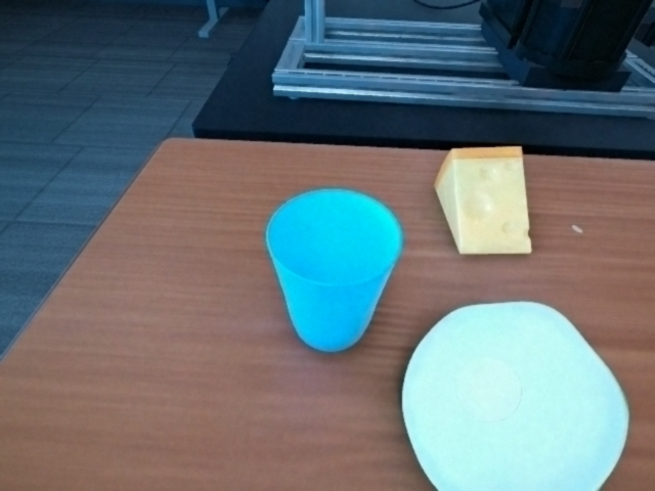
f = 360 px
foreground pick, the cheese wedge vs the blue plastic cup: The blue plastic cup.
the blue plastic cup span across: 4.0 cm.
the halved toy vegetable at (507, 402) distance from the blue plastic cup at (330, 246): 8.0 cm.
